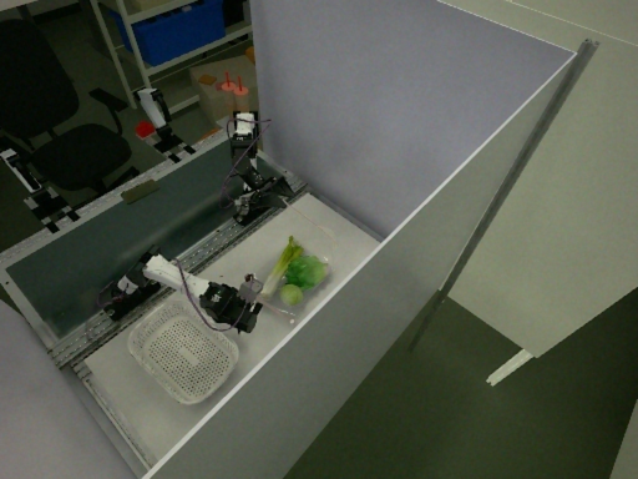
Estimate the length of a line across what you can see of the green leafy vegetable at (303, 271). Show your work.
Actual span ≈ 14.4 cm
Edge pixels: (287, 266), (323, 278)
Span in pixels = √((323 - 287)² + (278 - 266)²) = 38 px
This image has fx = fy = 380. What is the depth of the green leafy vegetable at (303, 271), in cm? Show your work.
Distance from the camera = focal length · actual span / span in pixels = 380 · 14.4 / 38 = 144.0 cm
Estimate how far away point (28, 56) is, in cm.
207.9
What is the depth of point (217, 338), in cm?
136.5
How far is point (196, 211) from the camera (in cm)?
171.0
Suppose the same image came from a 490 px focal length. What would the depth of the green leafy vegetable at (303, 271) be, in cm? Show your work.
Distance from the camera = focal length · actual span / span in pixels = 490 · 14.4 / 38 = 185.7 cm
